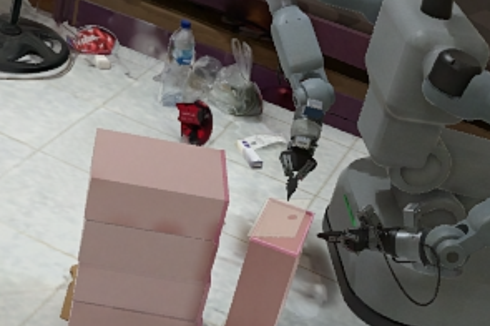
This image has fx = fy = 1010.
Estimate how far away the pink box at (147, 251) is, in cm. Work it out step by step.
Physical span: about 30.0 cm
Endpoints: (80, 239), (214, 263)
Span in pixels = sqrt((214 - 80)^2 + (263 - 239)^2) = 136 px
Distance = focal length * physical span / span in pixels = 1010 * 30.0 / 136 = 222.8 cm
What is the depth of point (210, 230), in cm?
219.9
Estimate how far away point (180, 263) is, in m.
2.247
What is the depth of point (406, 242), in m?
2.206
